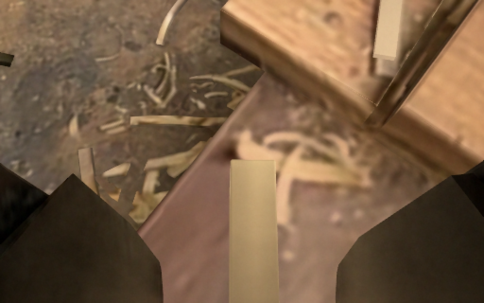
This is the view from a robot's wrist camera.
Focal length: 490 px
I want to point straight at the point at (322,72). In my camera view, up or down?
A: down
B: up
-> B: up
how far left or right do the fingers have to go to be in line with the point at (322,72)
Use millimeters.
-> Right 17 millimeters.
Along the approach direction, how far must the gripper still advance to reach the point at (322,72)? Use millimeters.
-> 23 millimeters.
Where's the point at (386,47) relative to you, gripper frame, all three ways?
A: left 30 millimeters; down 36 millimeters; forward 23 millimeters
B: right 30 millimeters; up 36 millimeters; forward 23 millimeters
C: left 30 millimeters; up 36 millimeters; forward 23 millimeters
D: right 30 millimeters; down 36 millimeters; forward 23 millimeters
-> B: right 30 millimeters; up 36 millimeters; forward 23 millimeters
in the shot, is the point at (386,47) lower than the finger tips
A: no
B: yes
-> A: no
